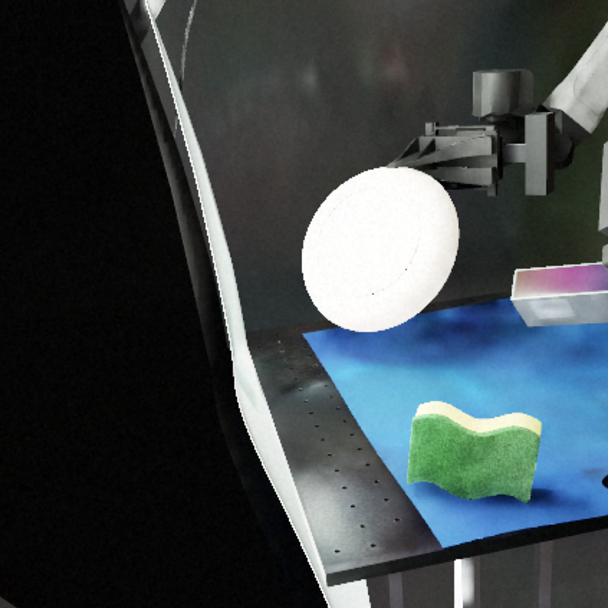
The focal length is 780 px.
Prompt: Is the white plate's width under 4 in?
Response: no

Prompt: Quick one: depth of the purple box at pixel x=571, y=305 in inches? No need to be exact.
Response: 32 in

